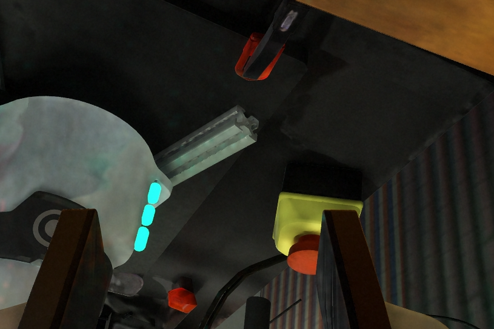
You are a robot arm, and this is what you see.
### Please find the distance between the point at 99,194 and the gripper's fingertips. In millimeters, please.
The fingertips are 368 millimeters from the point at 99,194.

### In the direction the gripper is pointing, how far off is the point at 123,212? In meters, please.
It's 0.297 meters.

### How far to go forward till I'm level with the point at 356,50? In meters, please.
0.367 meters in the pointing direction.

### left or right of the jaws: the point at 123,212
Easy: left.

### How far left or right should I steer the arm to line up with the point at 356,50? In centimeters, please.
About 10.5 centimeters right, I think.

